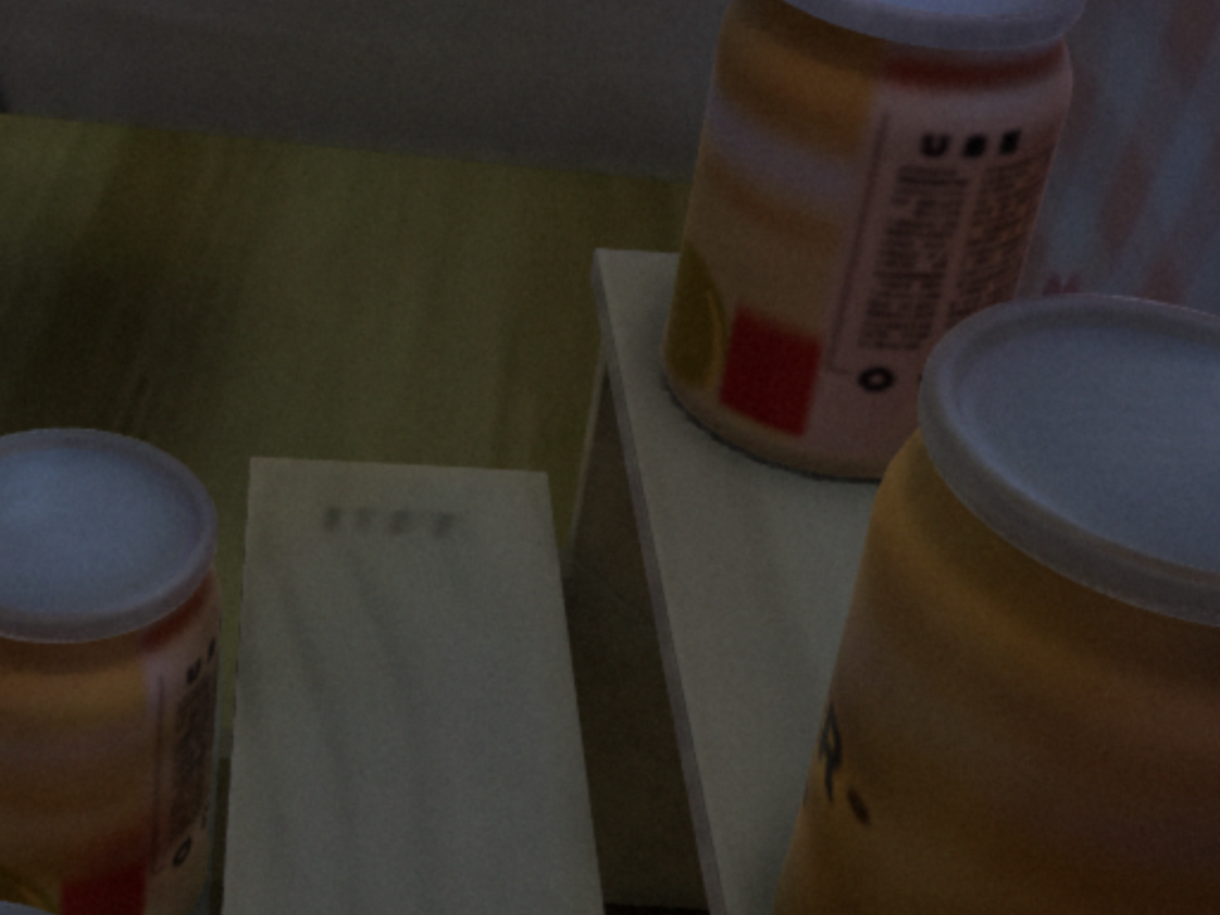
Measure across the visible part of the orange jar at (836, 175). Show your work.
Real span ≈ 6.1 cm
Opposite edges: (700, 141), (1036, 225)
Span in the image = sqrt((1036 - 700)^2 + (225 - 141)^2) = 346 px
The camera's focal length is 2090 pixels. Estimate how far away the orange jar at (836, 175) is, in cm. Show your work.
Distance = focal length * real span / span in the image = 2090 * 6.1 / 346 = 36.8 cm
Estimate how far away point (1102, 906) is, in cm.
24.0
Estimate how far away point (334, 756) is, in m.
0.401
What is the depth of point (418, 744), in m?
0.406
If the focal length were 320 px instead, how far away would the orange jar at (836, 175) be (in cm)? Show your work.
Distance = focal length * real span / span in the image = 320 * 6.1 / 346 = 5.6 cm
